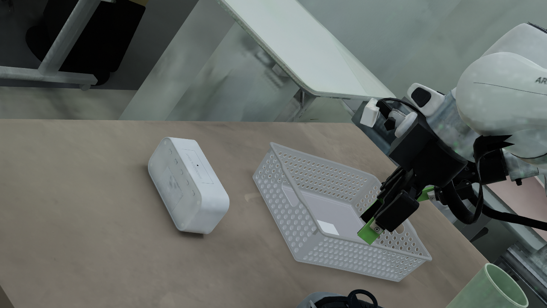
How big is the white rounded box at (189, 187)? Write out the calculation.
Real size: about 14.8 cm
Opposite edges: (163, 138), (212, 230)
Size in pixels = sqrt((212 - 163)^2 + (230 - 138)^2) = 104 px
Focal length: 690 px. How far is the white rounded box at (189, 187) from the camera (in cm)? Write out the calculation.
Distance = focal length * real size / size in pixels = 690 * 14.8 / 104 = 98.2 cm
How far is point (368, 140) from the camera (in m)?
1.747
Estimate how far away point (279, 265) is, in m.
1.027
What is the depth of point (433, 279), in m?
1.343
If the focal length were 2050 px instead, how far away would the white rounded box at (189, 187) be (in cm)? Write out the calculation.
Distance = focal length * real size / size in pixels = 2050 * 14.8 / 104 = 291.7 cm
